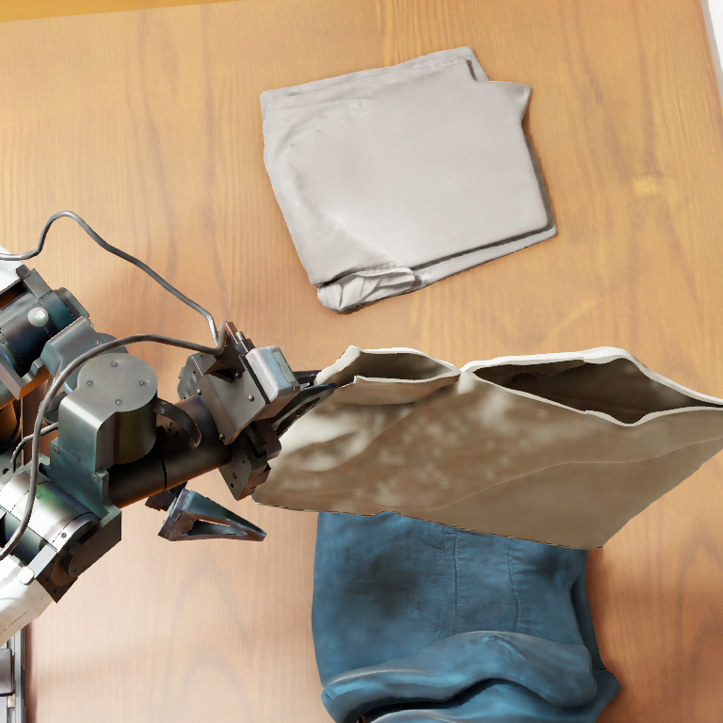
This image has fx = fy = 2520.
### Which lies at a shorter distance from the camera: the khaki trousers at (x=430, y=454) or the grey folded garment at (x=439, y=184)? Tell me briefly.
The khaki trousers is closer.

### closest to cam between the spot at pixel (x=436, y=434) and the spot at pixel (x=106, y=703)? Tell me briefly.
Should be the spot at pixel (x=436, y=434).

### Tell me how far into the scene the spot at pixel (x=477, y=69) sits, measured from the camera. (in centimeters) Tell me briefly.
Close to 267 cm.

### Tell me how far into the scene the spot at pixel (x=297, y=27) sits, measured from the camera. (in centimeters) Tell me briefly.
Roughly 272 cm.

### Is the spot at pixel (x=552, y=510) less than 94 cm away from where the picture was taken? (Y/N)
N.

